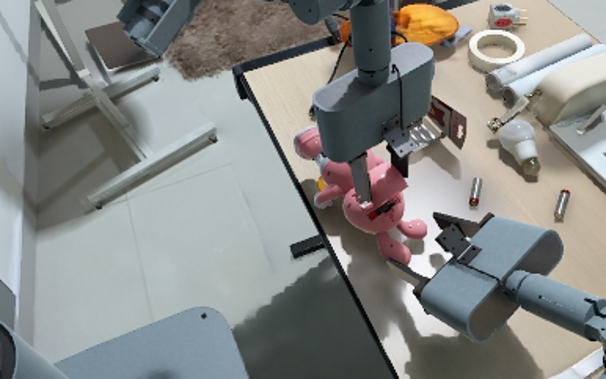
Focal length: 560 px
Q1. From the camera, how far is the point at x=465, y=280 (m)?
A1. 0.643 meters

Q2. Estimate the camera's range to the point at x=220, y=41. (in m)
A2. 2.370 meters

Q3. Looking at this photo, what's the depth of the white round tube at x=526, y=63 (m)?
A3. 1.004 meters

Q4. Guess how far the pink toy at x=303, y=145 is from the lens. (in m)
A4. 0.829 meters

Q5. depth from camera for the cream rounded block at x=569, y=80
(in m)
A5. 0.919 meters

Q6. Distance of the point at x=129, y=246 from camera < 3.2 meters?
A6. Yep

